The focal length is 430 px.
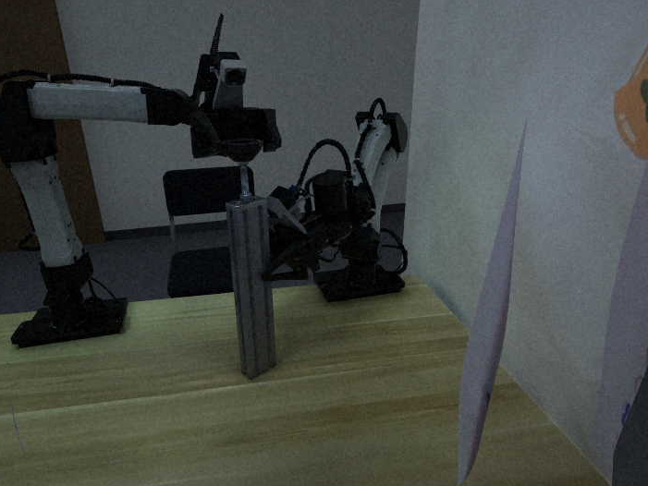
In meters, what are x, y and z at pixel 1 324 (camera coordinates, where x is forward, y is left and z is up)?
(0.886, 0.682, -0.173)

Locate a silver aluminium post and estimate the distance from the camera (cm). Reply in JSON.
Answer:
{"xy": [257, 247], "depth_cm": 65.5}

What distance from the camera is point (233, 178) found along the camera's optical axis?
6.368 ft

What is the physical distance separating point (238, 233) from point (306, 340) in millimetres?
306

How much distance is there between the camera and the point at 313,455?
1.907 feet

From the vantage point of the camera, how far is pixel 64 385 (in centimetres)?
71.1

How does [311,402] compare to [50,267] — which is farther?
[50,267]

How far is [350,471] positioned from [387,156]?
0.641 metres

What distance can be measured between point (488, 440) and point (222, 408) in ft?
1.299

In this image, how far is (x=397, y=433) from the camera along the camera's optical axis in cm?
61.7

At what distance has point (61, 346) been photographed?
32.10 inches

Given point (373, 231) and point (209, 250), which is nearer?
point (373, 231)

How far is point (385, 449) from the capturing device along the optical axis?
0.591 metres

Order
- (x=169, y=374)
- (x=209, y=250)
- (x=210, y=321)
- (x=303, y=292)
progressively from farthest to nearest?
(x=209, y=250), (x=303, y=292), (x=210, y=321), (x=169, y=374)

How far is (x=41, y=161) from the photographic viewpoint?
2.309 feet

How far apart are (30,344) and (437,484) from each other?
30.26 inches

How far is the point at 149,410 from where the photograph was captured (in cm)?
65.8

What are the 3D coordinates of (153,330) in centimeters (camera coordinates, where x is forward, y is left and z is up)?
(86.5, 34.9, -17.9)
